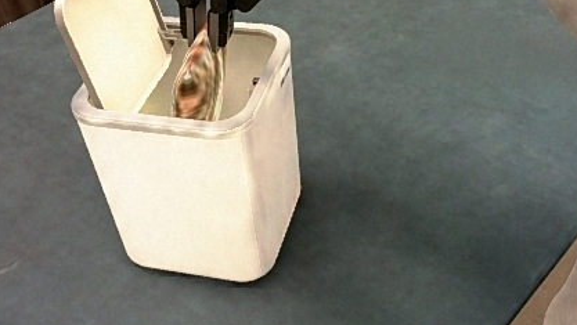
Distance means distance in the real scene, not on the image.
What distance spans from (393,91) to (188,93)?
32.0 centimetres

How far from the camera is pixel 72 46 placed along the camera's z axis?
20.56 inches

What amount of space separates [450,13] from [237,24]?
38.7 cm

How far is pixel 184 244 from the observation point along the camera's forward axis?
617 millimetres

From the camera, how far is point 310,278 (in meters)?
0.64

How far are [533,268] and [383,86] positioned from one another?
10.81 inches

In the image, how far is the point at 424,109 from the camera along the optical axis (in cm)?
78.8

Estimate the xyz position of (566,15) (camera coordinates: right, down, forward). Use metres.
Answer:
(0.113, -0.060, 0.312)

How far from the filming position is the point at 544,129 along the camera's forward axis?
0.75m

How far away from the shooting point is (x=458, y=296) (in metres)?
0.61

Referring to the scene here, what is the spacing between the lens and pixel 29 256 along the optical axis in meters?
0.68

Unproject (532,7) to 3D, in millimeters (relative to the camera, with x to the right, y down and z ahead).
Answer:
(292, -185, 918)

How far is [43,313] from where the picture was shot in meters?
0.63

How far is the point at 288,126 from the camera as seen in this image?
2.069ft

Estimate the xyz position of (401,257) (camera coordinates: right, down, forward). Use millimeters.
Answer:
(93, 78, 644)

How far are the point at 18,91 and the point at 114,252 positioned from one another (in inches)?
11.40

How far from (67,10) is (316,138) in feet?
1.02
